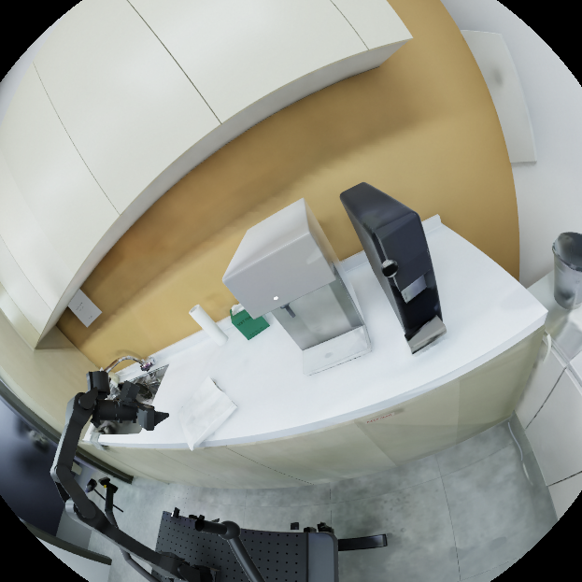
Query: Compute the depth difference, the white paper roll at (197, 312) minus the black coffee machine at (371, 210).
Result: It's 49.8 cm deeper.
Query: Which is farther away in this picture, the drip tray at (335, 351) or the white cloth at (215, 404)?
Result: Farther: the white cloth
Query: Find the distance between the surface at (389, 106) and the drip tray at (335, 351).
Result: It comes to 85.8 cm.
